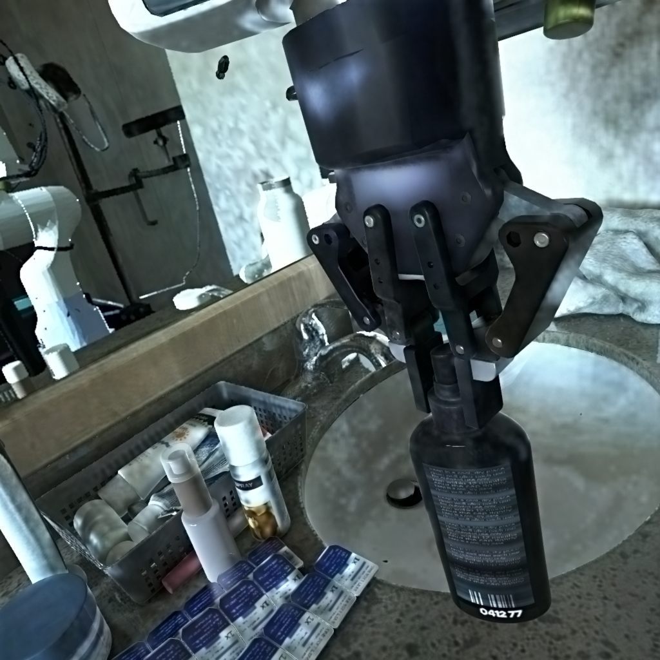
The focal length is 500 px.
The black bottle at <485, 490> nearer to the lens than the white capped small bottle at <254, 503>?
Yes.
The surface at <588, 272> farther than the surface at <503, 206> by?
19.0 inches.
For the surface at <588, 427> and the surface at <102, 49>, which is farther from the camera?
The surface at <588, 427>.
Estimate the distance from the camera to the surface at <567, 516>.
21.4 inches.
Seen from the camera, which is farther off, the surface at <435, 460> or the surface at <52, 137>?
The surface at <52, 137>.
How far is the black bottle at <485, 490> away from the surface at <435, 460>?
1.1 inches.
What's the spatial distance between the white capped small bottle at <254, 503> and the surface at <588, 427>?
16.9 inches.
